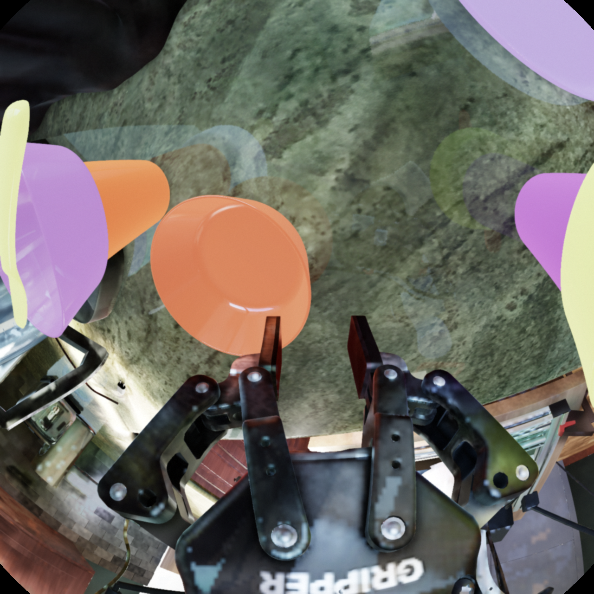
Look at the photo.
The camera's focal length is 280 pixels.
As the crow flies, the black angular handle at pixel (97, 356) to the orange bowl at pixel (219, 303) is 0.173 meters.
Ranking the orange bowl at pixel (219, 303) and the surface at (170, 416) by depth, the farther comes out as the orange bowl at pixel (219, 303).
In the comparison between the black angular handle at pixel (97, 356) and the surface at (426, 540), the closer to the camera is the surface at (426, 540).
